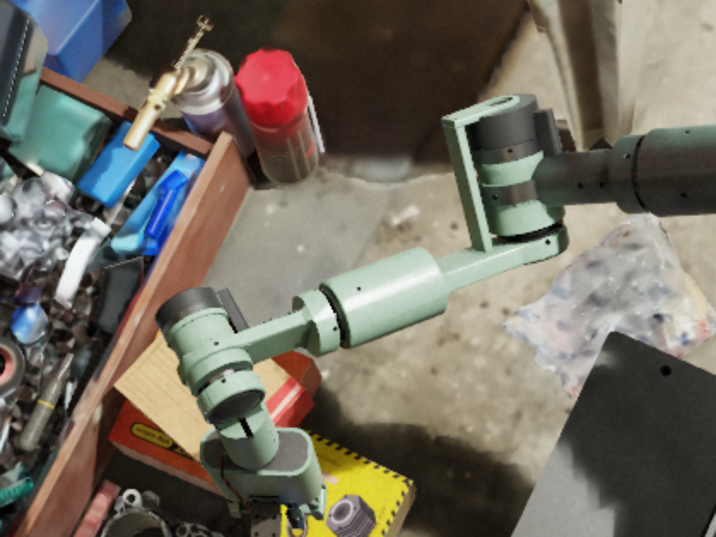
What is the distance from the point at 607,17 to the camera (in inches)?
82.70

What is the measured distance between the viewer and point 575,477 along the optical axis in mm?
1917

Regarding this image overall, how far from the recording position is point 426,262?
6.067ft

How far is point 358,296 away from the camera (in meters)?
1.824

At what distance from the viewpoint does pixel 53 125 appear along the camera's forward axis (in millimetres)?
2319

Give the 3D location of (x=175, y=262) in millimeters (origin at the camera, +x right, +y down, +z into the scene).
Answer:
(-188, -6, 2263)

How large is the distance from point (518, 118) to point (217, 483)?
1.389 feet

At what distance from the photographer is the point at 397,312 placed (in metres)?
1.835

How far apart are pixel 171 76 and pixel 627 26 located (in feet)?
1.484

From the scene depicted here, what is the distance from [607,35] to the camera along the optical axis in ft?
7.005

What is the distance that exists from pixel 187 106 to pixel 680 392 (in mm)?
630

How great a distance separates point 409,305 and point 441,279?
3.6cm

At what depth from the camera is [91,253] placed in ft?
7.528

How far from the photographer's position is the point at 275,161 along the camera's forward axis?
2.343m

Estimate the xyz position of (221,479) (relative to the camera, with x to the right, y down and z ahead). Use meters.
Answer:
(-0.121, 0.187, 1.937)

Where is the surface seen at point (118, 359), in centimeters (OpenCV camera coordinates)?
(-24.3, 9.3, 222.6)

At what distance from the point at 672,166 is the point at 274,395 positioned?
576 mm
